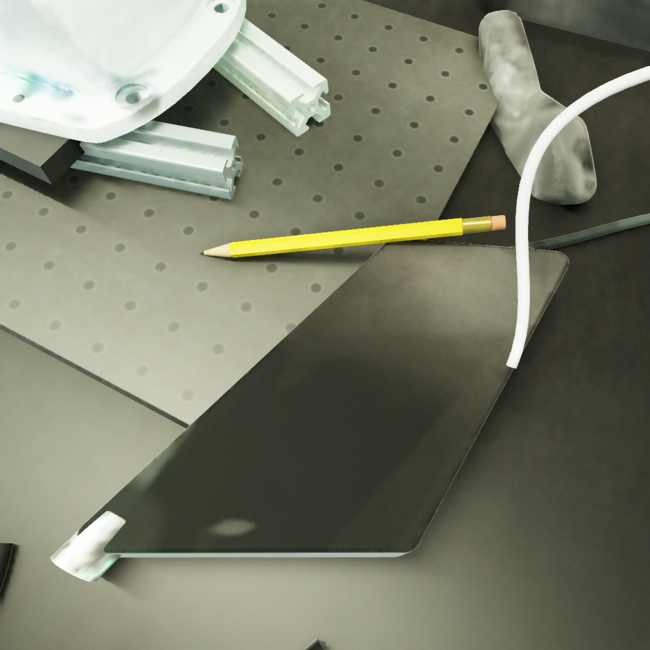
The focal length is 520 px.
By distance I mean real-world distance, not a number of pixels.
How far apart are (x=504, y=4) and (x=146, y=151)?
284mm

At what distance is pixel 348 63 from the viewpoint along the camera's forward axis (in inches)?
13.21

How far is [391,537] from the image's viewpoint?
0.638 feet

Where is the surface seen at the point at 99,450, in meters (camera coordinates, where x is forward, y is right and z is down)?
(0.236, -0.102, 0.057)

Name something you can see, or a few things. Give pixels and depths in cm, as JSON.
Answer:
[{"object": "yellow pencil", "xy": [497, 223], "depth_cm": 23.5}]

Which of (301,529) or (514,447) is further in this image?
(514,447)

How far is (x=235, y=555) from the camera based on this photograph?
207 millimetres

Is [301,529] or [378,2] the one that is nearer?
[301,529]

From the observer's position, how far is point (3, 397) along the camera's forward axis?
0.811 ft

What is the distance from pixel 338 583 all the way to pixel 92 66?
0.851ft

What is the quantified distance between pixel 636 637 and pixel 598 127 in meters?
0.28

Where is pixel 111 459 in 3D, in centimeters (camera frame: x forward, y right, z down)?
(23.5, -9.6, 6.0)

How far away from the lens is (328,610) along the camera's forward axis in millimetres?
208

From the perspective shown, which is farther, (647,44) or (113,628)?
(647,44)

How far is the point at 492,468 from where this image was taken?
0.23 m

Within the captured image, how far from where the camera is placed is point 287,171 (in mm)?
295

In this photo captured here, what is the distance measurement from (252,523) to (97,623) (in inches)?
3.03

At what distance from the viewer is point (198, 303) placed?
256 millimetres
